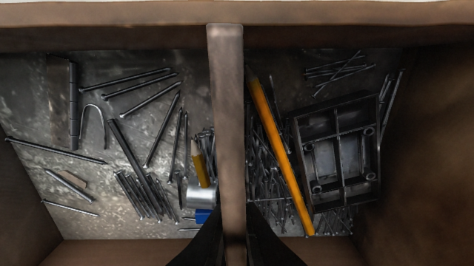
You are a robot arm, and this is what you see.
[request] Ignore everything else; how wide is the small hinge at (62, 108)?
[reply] roughly 1.8 cm
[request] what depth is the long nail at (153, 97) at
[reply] roughly 11.0 cm
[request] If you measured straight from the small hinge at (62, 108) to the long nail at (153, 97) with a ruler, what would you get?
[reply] roughly 6.0 cm
